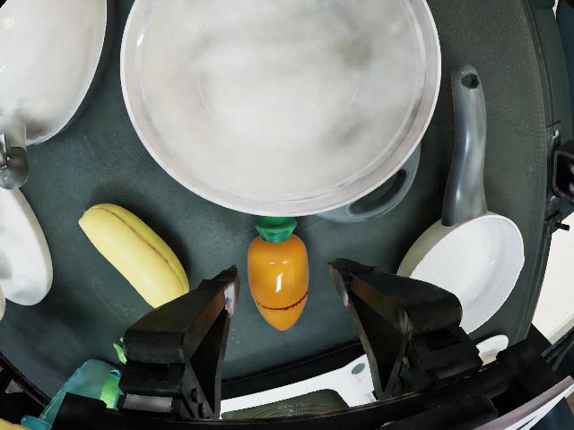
Of the yellow banana near 125,241 and the spot at pixel 39,296, which lies nearer to the camera?
1) the spot at pixel 39,296
2) the yellow banana near 125,241
2
Where along the depth axis is the spot at pixel 165,141, counting from the camera?
1) 10 centimeters
2) 17 centimeters
3) 29 centimeters
1
Which is more close to camera, the orange carrot near 282,273 or the white pan near 490,247?
1) the orange carrot
2) the white pan
1
Need to know the nearer one: the spot at pixel 148,165 or the spot at pixel 276,207.
1) the spot at pixel 276,207
2) the spot at pixel 148,165
1
How far apart, point to point, are the orange carrot near 282,273 and the white pan near 490,247?
1) 18 centimeters
2) 25 centimeters
1
Which is the more faraway one, the spot at pixel 47,182 or the spot at pixel 81,52?
1) the spot at pixel 81,52
2) the spot at pixel 47,182
2
How far away does the spot at pixel 152,106 sit from the point where this was shot?
1) 36 centimeters
2) 70 centimeters
3) 9 centimeters
4) 18 centimeters
3
